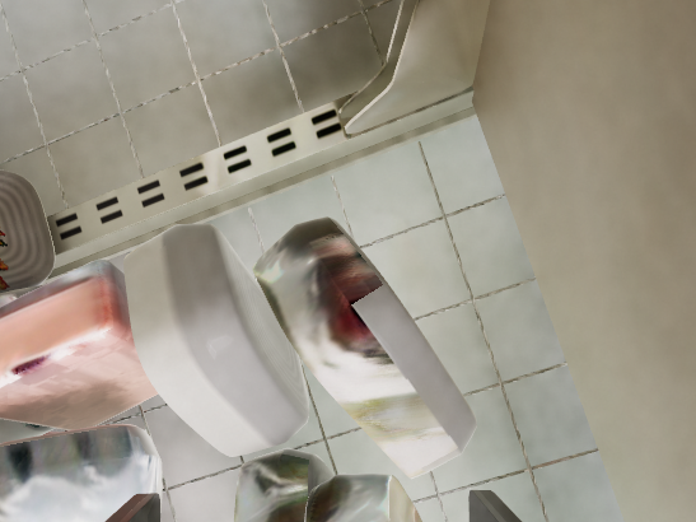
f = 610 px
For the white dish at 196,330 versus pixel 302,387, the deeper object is pixel 302,387.
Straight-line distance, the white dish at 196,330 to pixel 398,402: 3.6 inches.
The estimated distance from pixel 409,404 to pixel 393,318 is 1.7 inches.
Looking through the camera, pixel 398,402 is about 10.4 inches away.
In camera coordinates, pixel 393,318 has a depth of 9.8 inches.
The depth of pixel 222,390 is 10.4 inches.
